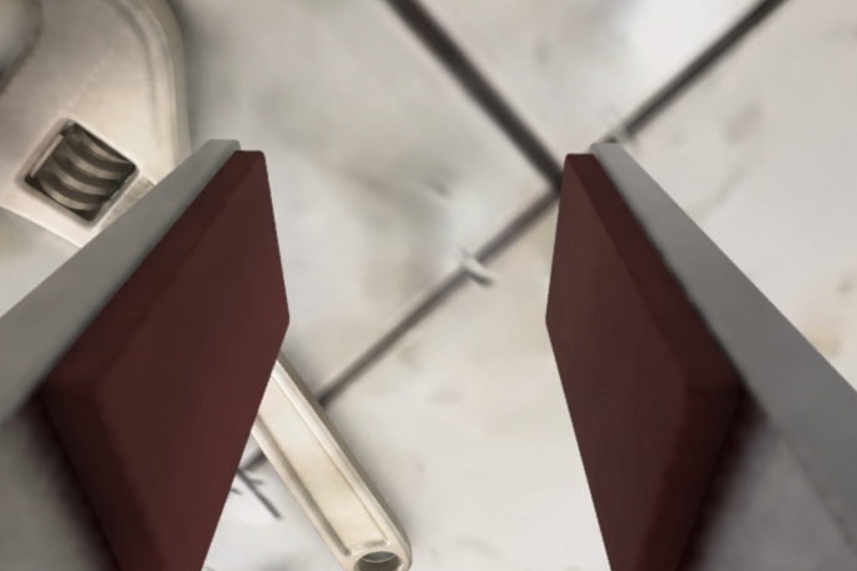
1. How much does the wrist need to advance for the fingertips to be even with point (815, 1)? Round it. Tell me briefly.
8 cm.
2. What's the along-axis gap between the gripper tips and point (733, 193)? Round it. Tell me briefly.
About 8 cm, forward only.
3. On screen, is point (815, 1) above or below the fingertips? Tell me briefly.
In the image, point (815, 1) is above the fingertips.
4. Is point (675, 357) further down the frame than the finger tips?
Yes.
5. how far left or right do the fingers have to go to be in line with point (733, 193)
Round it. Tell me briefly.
From here, 8 cm to the right.
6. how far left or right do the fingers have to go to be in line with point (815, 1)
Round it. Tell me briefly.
Around 8 cm to the right.
